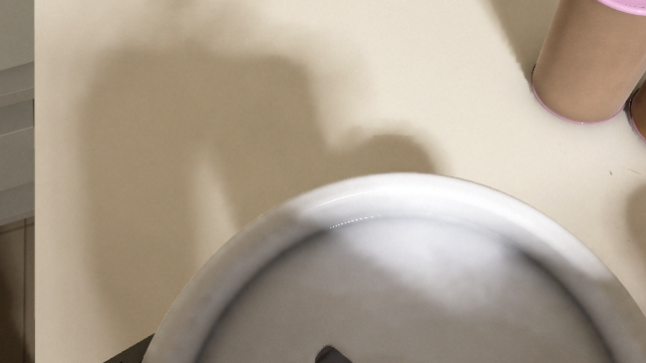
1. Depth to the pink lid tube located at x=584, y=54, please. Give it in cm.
Close to 29.6 cm.
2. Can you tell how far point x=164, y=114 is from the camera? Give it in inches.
Point x=164, y=114 sits about 15.5 in away.
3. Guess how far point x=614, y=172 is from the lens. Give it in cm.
Point x=614, y=172 sits about 32.9 cm away.
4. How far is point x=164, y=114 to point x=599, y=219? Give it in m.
Roughly 0.314 m.
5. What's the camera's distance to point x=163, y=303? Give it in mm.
I'd estimate 326 mm.
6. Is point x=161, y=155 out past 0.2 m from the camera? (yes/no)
yes
